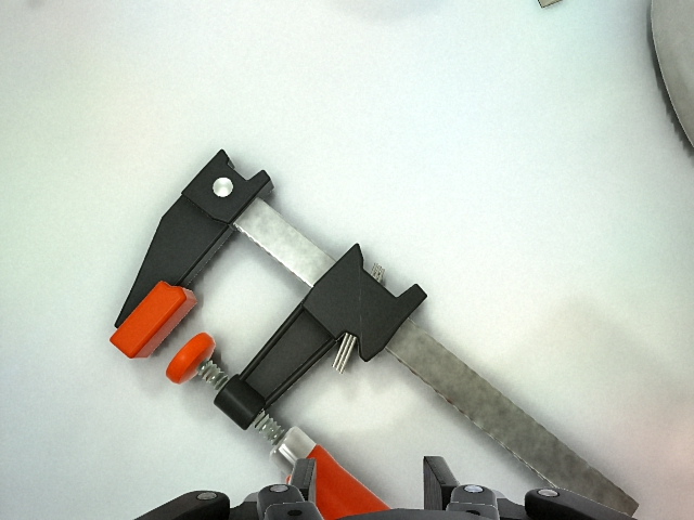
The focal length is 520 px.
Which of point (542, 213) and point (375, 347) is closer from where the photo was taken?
point (375, 347)

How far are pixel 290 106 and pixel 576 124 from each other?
0.493 feet

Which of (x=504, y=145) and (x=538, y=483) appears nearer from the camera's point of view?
(x=538, y=483)

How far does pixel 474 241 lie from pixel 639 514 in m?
0.149

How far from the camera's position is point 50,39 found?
0.923 ft

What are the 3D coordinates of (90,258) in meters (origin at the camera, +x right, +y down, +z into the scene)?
(-0.131, -0.001, 0.263)

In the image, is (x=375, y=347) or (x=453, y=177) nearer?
(x=375, y=347)

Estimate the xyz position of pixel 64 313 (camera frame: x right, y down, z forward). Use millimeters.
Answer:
(-142, 27, 259)

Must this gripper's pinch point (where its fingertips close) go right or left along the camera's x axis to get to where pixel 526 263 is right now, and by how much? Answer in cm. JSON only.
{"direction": "right", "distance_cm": 8.2}

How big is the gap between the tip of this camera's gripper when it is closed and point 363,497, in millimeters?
47

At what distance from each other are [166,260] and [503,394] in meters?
0.170

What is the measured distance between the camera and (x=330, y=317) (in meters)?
0.239

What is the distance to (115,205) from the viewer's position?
26.7 centimetres

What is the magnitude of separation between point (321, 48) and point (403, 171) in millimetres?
82

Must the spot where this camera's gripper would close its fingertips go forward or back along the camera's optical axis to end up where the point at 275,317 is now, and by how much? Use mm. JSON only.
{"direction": "forward", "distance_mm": 72}

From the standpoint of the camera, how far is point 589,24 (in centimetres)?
27.8

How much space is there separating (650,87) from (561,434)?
18.6 centimetres

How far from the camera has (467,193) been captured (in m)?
0.266

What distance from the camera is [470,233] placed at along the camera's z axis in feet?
0.862

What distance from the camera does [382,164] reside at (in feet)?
0.881

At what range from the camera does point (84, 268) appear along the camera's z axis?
0.263 metres

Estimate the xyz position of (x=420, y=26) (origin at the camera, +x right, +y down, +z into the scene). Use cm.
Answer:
(4.0, -12.6, 28.0)

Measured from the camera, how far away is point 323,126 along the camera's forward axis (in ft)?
0.893

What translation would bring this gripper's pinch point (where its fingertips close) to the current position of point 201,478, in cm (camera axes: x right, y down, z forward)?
(-7.8, 2.3, 6.1)

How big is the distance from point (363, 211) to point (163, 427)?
14.5 centimetres
